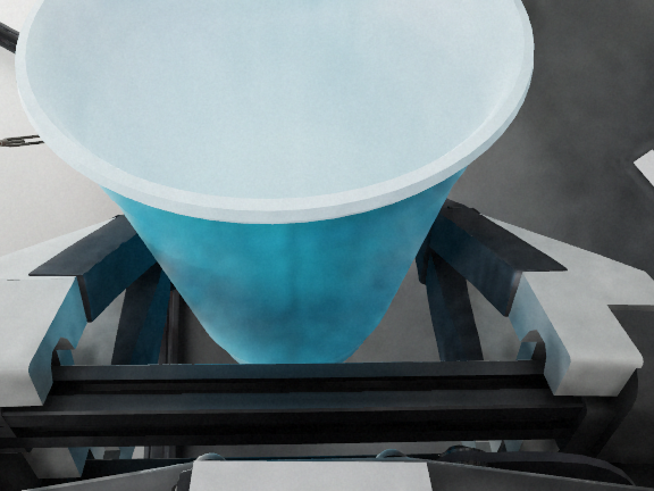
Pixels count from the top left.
- Estimate, in the real 3D scene, the distance from pixel column 256, row 211 to pixel column 613, row 424.
A: 4 cm B: 1 cm C: 2 cm D: 7 cm
- D: 7 cm
- Estimate, in the real 3D scene, the distance from pixel column 625, row 450 to pixel column 147, row 109.
A: 12 cm B: 19 cm
- A: 12 cm
- Estimate, in the real 3D scene, the distance from pixel column 200, row 205 to pixel column 537, row 346.
A: 7 cm B: 4 cm
- A: 7 cm
- Tell me the distance from the viewpoint to pixel column 613, row 424.
A: 3 cm B: 9 cm C: 4 cm D: 6 cm
- B: 9 cm
- So which is further, pixel column 200, row 205 or pixel column 192, row 292?
A: pixel column 192, row 292 B: pixel column 200, row 205
- A: pixel column 192, row 292
- Determine the additional camera distance of pixel column 625, row 450 over pixel column 256, row 211. Roughly is fine.
- 2 cm
- Would you say pixel column 537, row 346 lies more than 20 cm from where the camera is?
A: Yes B: No
- B: No
- What distance separates pixel column 147, row 109 from the camera?
A: 24 cm B: 13 cm
- B: 13 cm
